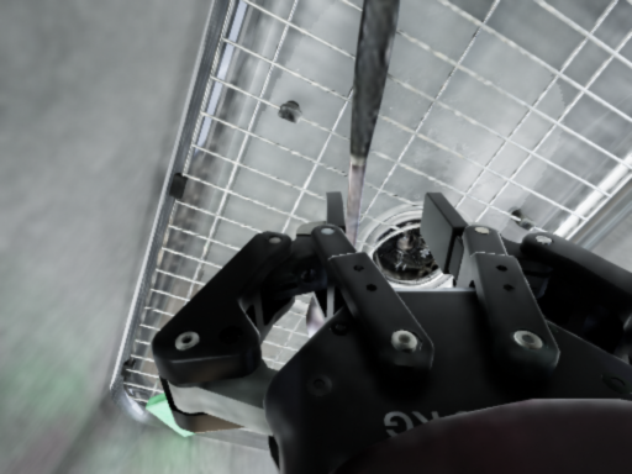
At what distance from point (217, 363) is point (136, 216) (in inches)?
8.43

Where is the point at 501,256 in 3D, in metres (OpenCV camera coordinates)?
(0.054, 0.006, 0.101)

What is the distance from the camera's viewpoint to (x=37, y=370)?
8.08 inches

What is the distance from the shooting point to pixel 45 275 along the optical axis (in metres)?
0.168

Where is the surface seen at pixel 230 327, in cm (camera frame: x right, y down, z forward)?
(-2.0, 2.2, 8.3)

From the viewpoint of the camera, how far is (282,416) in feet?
0.217

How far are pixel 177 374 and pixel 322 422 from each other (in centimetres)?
3.4

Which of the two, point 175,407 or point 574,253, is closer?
point 175,407

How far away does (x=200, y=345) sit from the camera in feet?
0.253

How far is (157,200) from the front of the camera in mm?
286

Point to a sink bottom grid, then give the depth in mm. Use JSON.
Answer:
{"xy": [461, 121], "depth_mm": 292}

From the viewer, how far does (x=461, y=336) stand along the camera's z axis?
0.083 meters

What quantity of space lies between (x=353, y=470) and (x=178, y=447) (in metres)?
0.513

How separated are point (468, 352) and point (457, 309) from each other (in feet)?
0.049

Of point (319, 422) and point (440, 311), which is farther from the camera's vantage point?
point (440, 311)

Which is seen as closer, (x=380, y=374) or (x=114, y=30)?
(x=380, y=374)

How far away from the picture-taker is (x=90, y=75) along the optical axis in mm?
137

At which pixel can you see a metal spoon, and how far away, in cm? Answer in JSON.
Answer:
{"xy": [374, 54], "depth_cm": 22.5}

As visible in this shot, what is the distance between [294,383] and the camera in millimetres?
71
